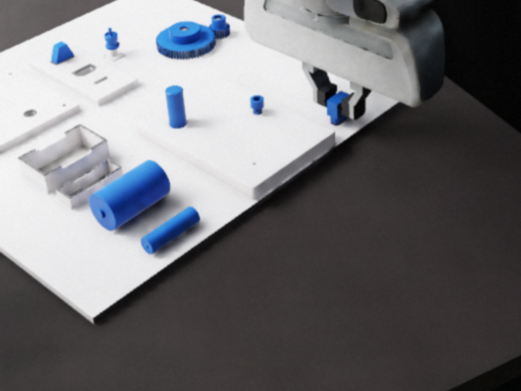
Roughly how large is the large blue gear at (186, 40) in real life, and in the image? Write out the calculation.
Real size ≈ 6.3 cm
Opposite edges: (156, 40), (215, 40)
Apparent size = 215 − 156 = 59 px
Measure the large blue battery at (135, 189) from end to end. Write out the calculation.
Real size ≈ 6.6 cm
Opposite edges: (94, 217), (164, 171)
Apparent size = √((164 − 94)² + (217 − 171)²) = 84 px
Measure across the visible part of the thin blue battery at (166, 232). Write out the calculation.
Real size ≈ 5.2 cm
Opposite edges: (143, 248), (197, 212)
Apparent size = √((197 − 143)² + (248 − 212)²) = 65 px
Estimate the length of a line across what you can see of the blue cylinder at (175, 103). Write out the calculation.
Real size ≈ 3.9 cm
Opposite edges: (173, 85), (178, 128)
Apparent size = √((178 − 173)² + (128 − 85)²) = 43 px
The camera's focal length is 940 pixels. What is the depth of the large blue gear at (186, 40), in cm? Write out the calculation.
Depth = focal length × real size ÷ apparent size = 940 × 6.3 ÷ 59 = 100.4 cm
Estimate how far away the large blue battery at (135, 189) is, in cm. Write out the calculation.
Depth = focal length × real size ÷ apparent size = 940 × 6.6 ÷ 84 = 73.9 cm
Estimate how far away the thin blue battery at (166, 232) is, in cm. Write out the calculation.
Depth = focal length × real size ÷ apparent size = 940 × 5.2 ÷ 65 = 75.2 cm
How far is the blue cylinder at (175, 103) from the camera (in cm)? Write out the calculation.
Depth = focal length × real size ÷ apparent size = 940 × 3.9 ÷ 43 = 85.3 cm
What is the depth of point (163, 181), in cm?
76.4
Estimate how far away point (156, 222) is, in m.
0.756
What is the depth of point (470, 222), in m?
0.757
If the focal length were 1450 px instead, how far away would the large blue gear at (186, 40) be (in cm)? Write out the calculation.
Depth = focal length × real size ÷ apparent size = 1450 × 6.3 ÷ 59 = 154.8 cm
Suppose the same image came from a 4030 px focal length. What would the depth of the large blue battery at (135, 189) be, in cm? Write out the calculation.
Depth = focal length × real size ÷ apparent size = 4030 × 6.6 ÷ 84 = 316.6 cm
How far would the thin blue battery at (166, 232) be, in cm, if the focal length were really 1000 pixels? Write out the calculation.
Depth = focal length × real size ÷ apparent size = 1000 × 5.2 ÷ 65 = 80.0 cm
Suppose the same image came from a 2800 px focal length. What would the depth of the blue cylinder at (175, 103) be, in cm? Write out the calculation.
Depth = focal length × real size ÷ apparent size = 2800 × 3.9 ÷ 43 = 254.0 cm
